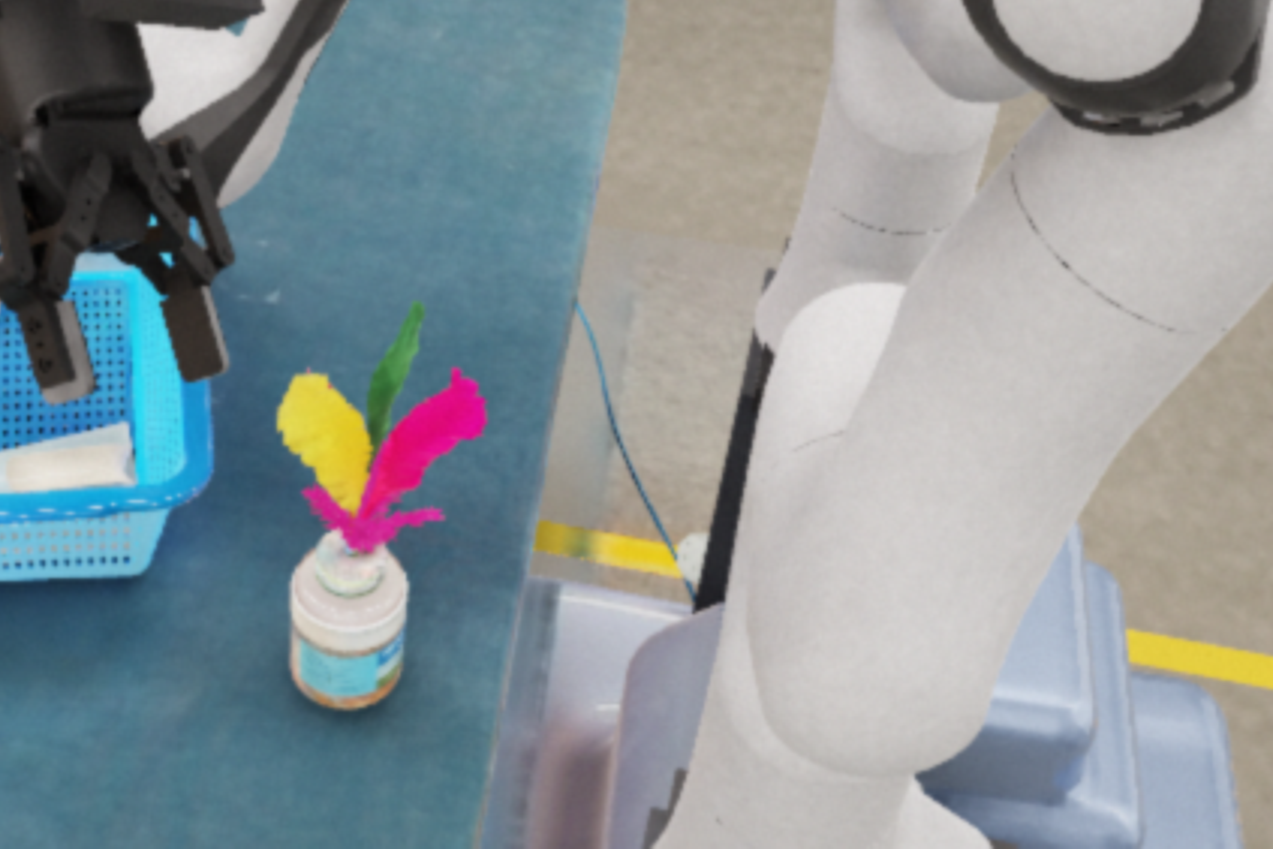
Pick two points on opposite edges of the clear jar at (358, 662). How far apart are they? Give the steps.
Physical span ≈ 6.5 cm
Edges: (292, 664), (402, 661)
Apparent span = sqrt((402 - 292)^2 + (664 - 661)^2) = 110 px
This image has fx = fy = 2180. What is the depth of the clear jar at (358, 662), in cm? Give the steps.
Depth = focal length * physical span / apparent span = 2180 * 6.5 / 110 = 128.8 cm
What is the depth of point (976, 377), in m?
0.850
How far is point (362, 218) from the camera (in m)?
1.614
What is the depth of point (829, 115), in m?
1.416
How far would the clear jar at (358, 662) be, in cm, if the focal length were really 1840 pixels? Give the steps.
Depth = focal length * physical span / apparent span = 1840 * 6.5 / 110 = 108.7 cm
